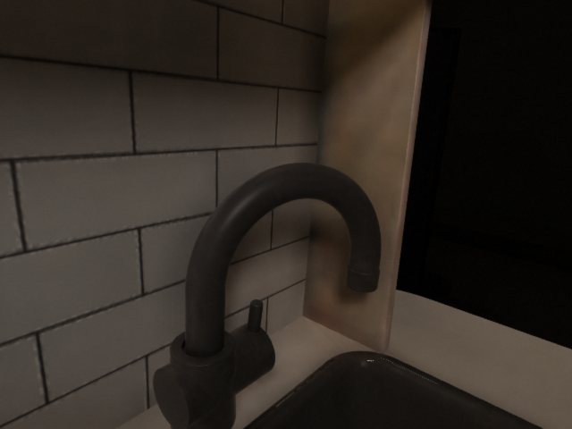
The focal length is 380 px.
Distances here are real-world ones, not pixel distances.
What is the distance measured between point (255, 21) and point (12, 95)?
13.1 cm

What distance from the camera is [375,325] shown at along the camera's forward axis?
0.277m

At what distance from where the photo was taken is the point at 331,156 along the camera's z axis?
0.279 meters

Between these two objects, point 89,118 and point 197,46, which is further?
point 197,46

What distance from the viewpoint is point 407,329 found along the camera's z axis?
1.021 feet

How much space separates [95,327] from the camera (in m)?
0.183

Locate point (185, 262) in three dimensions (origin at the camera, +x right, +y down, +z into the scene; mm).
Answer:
(-57, 27, 216)

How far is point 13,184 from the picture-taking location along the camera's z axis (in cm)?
14.5

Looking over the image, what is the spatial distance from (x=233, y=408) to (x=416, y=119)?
0.669 ft

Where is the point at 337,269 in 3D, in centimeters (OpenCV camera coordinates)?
(4.0, 4.2, 29.2)

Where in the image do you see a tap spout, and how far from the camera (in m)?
(206, 307), 0.183 m

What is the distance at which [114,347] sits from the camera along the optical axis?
0.194 m

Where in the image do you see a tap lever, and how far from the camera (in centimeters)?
(250,327), 22.4 centimeters

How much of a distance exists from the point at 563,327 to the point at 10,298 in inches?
67.17

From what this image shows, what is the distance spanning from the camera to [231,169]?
22.7 centimetres

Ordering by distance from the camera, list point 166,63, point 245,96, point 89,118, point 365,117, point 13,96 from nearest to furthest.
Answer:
point 13,96, point 89,118, point 166,63, point 245,96, point 365,117

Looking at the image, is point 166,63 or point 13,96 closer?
point 13,96

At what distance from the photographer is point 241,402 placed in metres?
0.227

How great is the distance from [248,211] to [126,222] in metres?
0.060
